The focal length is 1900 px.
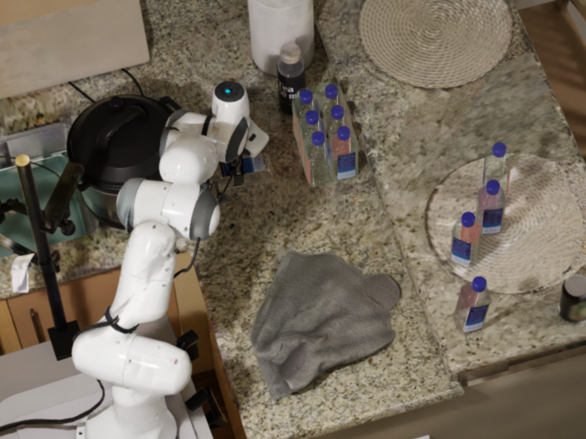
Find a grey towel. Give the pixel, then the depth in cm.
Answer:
[308,293], 442.0 cm

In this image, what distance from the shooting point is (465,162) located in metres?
4.508

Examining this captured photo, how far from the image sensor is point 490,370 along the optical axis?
4.366 m

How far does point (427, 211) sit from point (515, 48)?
1.714ft

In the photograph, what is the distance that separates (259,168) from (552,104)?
2.378 ft

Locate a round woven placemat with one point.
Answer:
(457, 29)

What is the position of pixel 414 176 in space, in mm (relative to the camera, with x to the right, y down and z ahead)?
(287, -102, 4491)

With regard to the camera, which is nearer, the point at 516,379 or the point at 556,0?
the point at 516,379

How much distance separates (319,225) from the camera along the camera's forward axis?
4565 millimetres

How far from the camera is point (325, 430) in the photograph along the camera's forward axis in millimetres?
4298

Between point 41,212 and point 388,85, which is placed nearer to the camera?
point 41,212

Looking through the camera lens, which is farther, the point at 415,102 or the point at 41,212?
the point at 415,102

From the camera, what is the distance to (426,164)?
4.508 meters

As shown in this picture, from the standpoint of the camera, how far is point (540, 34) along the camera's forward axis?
5054mm

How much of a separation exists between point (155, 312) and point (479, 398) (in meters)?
0.936

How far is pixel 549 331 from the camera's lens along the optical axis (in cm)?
426.8

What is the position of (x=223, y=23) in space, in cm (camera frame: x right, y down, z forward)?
(-17.8, -50.6, 488.8)

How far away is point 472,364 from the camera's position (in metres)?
4.234

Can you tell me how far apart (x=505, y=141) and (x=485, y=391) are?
1.971 feet
